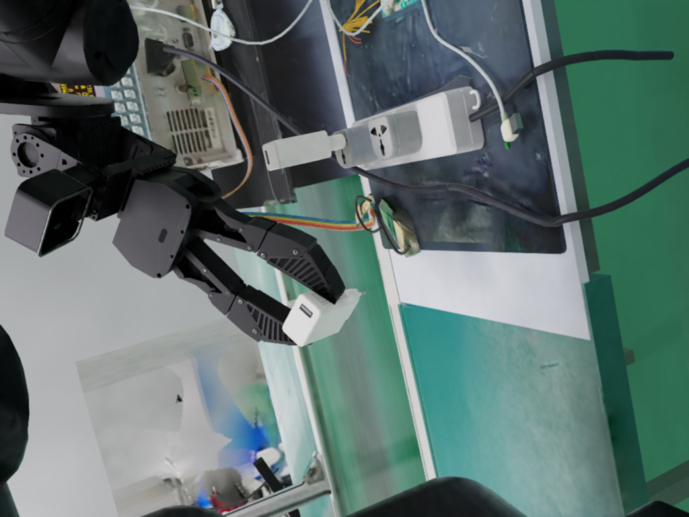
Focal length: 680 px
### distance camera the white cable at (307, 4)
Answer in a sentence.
From where the picture was taken, the white cable at (307, 4) is about 69.5 centimetres away.

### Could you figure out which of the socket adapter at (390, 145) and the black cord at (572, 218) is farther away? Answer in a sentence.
Comparing the socket adapter at (390, 145) with the black cord at (572, 218), the object at greater depth is the socket adapter.

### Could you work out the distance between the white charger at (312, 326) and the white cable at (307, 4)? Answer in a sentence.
The Euclidean distance from the white charger at (312, 326) to the white cable at (307, 4) measures 35.6 centimetres.

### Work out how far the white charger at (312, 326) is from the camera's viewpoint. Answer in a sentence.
The white charger at (312, 326) is at a depth of 52.7 centimetres.

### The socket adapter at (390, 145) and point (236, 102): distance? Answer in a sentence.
Measured in 3D, the distance from the socket adapter at (390, 145) to point (236, 102) is 33.6 centimetres.

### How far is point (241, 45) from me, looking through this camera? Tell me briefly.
Point (241, 45) lies at roughly 76.1 centimetres from the camera.

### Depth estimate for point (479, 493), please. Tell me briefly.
The depth of point (479, 493) is 38.4 centimetres.

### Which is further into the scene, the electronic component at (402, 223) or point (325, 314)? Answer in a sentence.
As for the electronic component at (402, 223) and point (325, 314), the farther away is the electronic component at (402, 223).

